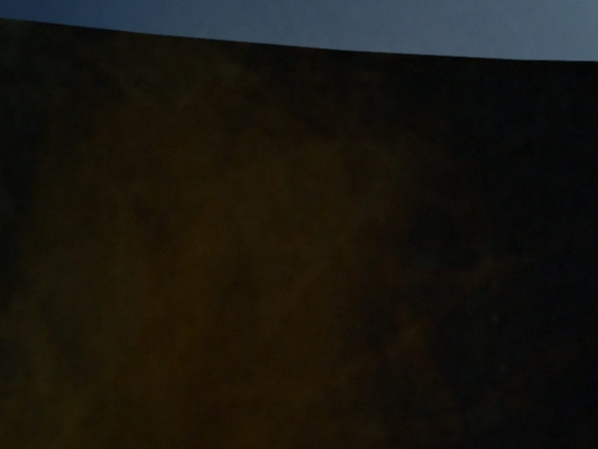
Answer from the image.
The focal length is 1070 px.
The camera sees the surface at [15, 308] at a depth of 28 mm.
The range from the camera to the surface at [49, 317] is 28 mm.
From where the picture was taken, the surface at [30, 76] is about 23 mm away.
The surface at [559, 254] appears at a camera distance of 23 mm.
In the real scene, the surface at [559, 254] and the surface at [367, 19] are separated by 7 mm, point to point.
